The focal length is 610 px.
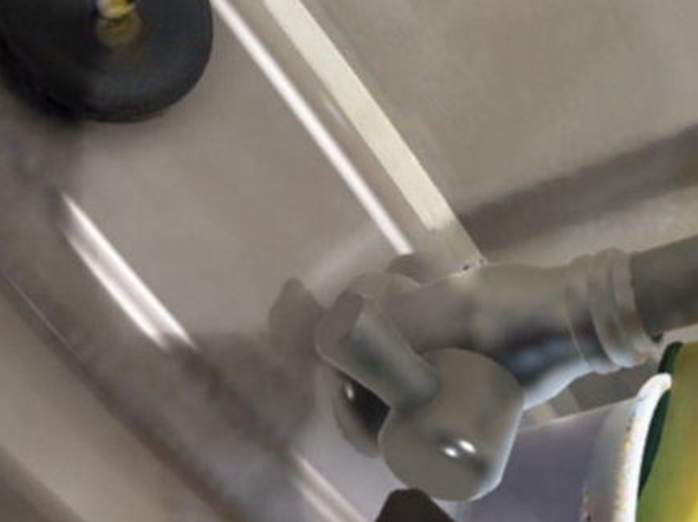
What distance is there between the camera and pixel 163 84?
123 millimetres

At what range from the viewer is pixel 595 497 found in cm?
13.1

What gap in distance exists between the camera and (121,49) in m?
0.118

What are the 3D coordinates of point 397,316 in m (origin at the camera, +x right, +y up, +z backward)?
(0.011, -0.013, -0.145)

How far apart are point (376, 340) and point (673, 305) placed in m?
0.058

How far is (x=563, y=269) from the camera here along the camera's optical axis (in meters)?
0.126

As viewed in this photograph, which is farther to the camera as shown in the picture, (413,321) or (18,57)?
(413,321)

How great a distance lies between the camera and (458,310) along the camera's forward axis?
13.1 cm

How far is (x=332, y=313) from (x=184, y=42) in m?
0.070

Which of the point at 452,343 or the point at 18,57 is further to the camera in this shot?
the point at 452,343

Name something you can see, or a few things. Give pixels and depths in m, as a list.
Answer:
- black sink stopper (66,0): 0.111 m
- grey faucet handle (458,406): 0.114 m

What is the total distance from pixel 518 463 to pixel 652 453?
0.038 metres

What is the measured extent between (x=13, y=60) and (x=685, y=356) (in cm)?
18.0

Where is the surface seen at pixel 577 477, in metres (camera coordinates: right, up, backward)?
(0.057, -0.054, -0.140)

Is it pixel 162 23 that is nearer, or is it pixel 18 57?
pixel 18 57

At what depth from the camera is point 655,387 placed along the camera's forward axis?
14.5 centimetres

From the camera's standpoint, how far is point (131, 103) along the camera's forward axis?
11.7 cm

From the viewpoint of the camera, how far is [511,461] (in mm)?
164
